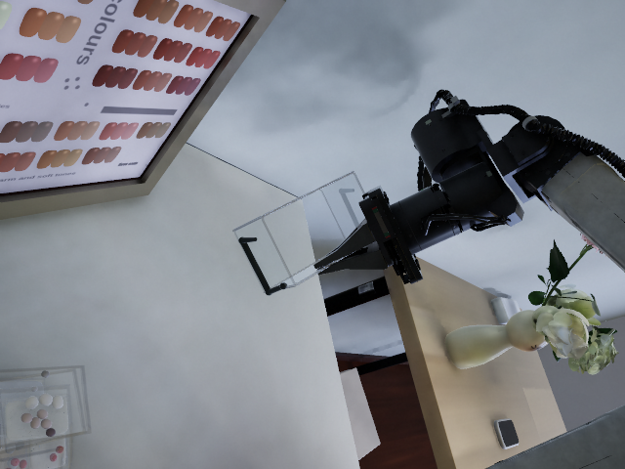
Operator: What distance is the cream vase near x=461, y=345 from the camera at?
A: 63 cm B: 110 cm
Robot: B
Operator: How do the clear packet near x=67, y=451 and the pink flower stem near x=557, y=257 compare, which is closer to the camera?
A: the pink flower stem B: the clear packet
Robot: B
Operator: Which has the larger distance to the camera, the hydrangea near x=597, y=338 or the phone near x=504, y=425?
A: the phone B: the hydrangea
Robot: A
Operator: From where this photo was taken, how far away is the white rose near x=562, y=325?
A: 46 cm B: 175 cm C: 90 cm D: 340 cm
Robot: C
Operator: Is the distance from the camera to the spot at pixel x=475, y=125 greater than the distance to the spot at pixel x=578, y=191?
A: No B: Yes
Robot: B
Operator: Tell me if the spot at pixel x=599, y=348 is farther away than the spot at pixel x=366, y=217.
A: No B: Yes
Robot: B
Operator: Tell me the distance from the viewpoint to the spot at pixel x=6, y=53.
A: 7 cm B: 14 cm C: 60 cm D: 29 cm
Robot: D
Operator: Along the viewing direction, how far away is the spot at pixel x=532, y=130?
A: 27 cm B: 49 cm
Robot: B
